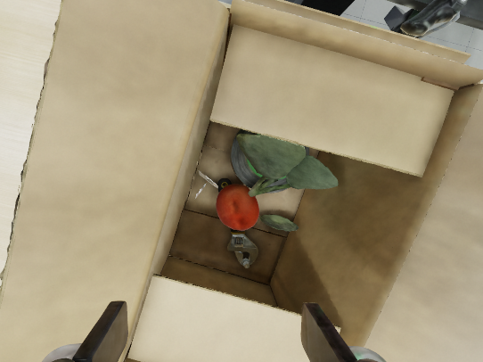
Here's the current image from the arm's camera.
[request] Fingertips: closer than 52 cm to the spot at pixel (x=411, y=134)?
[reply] Yes.
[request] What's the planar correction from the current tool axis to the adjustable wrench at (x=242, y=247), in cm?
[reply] Move the gripper 5.5 cm to the right and 9.6 cm down.
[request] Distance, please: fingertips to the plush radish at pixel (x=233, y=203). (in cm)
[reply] Around 25.6 cm, I'd say.
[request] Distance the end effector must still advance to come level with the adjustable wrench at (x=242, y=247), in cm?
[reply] Approximately 32.6 cm.
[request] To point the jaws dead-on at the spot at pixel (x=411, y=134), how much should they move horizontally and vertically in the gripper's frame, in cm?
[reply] To center the spot at pixel (x=411, y=134) on the tool axis, the gripper moves 17.1 cm to the right and 9.5 cm up.
